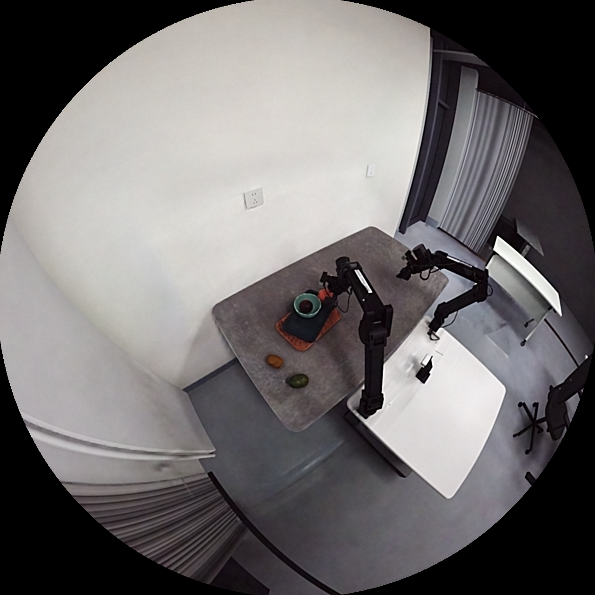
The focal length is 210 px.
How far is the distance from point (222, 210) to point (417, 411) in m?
1.19

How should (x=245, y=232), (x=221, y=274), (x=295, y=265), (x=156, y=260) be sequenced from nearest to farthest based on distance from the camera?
1. (x=156, y=260)
2. (x=245, y=232)
3. (x=221, y=274)
4. (x=295, y=265)

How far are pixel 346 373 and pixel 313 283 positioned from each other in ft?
1.77

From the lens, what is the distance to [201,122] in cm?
47.7

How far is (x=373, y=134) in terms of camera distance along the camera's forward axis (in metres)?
0.94

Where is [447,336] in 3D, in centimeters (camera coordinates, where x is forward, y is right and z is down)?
(91.7, 82.3, 21.3)

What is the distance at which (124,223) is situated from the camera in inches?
20.83

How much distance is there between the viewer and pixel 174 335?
1019 mm

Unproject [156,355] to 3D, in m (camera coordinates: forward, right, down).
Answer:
(1.009, -0.842, 0.347)

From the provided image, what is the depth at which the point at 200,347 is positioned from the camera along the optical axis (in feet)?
4.05

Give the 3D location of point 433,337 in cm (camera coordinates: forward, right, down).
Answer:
(92.1, 72.1, 21.3)

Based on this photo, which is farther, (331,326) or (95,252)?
(331,326)

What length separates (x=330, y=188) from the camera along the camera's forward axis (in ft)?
3.50

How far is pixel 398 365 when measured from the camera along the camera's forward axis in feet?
2.77

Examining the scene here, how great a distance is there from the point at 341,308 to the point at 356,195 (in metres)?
0.78

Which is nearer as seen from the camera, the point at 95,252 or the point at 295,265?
the point at 95,252

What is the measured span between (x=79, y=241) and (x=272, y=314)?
3.096 feet

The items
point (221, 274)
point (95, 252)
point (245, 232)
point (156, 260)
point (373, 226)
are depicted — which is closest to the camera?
point (95, 252)

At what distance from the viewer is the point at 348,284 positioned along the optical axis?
0.78 metres

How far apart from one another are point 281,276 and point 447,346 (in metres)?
1.02

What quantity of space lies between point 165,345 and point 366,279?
43.67 inches

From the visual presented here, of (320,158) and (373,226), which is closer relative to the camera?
(320,158)

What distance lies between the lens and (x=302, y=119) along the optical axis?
2.214 feet
